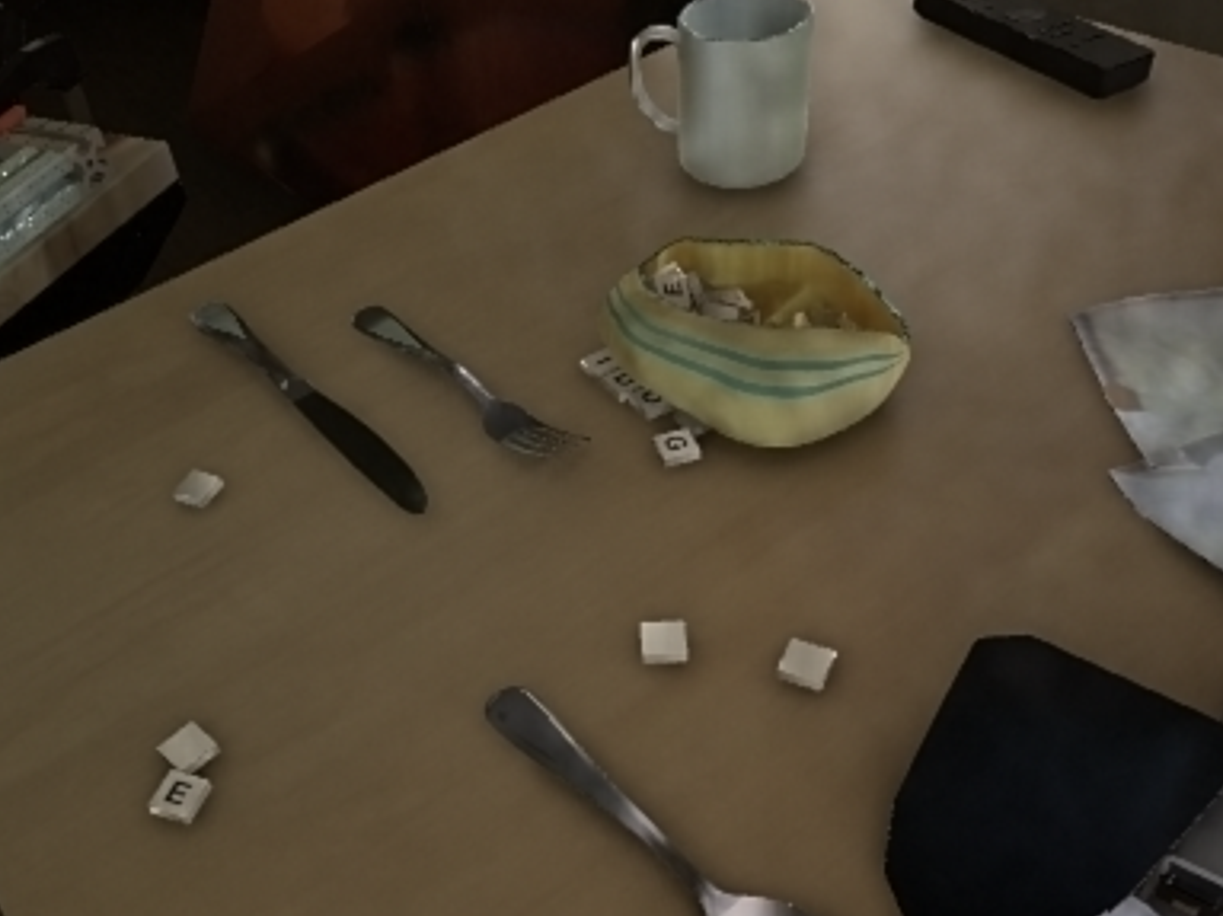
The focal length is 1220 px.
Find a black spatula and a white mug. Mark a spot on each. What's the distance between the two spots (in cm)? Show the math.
Black spatula: pixel (1087, 805), depth ≈ 41.9 cm
White mug: pixel (752, 87), depth ≈ 73.6 cm
Difference across the image ≈ 36.2 cm
Depth difference = 73.6 - 41.9 = 31.7 cm
Straight-line distance = √(difference across the image² + depth difference²) = √(36.2² + 31.7²) = 48.1 cm
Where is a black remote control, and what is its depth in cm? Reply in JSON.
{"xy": [1042, 39], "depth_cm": 82.8}
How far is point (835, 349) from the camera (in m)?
0.594
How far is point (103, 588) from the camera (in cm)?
60.4
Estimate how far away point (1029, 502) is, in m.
0.562
